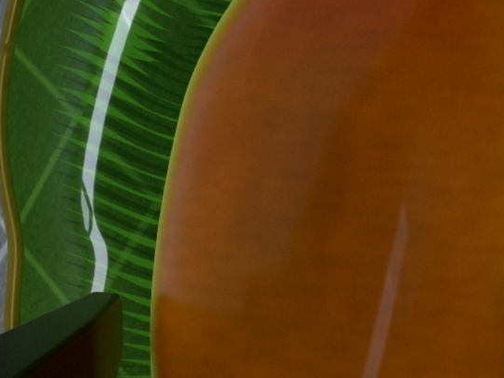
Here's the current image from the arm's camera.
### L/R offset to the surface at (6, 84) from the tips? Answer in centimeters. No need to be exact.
7 cm left.

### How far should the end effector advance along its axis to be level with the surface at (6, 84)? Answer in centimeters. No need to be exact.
~5 cm.

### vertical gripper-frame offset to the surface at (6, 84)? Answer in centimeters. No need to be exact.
3 cm up.

